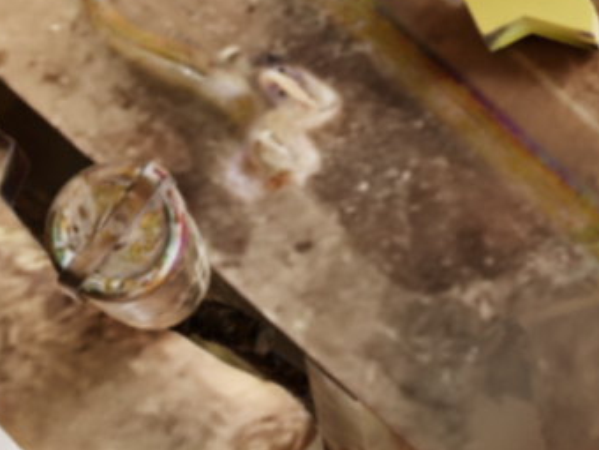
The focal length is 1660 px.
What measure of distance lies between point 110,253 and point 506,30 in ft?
0.964

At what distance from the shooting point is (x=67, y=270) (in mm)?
919

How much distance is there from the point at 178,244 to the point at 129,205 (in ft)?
0.117

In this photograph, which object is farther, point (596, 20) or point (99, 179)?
point (596, 20)

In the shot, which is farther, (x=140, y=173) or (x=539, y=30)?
(x=539, y=30)

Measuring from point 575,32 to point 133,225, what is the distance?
0.987 ft

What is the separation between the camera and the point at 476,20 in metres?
1.036

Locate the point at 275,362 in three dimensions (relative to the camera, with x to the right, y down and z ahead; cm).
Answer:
(-1.6, 9.2, 111.4)

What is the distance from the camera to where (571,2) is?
1.020 meters

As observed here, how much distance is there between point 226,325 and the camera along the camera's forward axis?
1059 mm

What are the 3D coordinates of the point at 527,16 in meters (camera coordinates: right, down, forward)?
(0.141, -0.129, 1.026)

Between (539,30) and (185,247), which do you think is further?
(539,30)

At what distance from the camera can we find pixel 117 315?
3.191 ft

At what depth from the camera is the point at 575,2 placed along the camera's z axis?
1020mm

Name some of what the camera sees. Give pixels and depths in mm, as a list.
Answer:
- mottled cylinder (145, 269): 922 mm

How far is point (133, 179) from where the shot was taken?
3.062 feet

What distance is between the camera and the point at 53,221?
0.931 m
